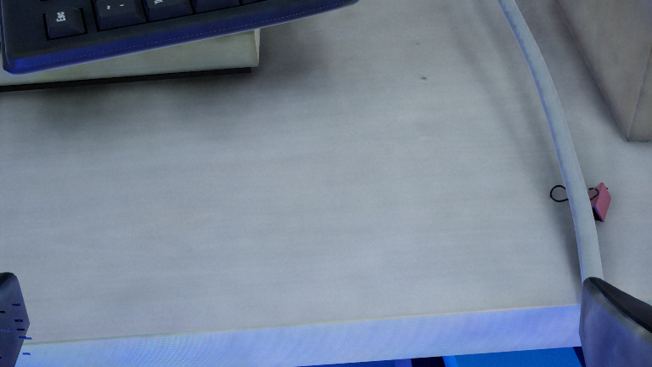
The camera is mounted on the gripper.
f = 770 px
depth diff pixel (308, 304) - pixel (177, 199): -1.9 inches
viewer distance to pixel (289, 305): 11.4 inches
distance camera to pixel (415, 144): 14.0 inches
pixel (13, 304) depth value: 4.5 inches
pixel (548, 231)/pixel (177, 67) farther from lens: Pixel (177, 67)
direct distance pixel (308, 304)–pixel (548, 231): 4.0 inches
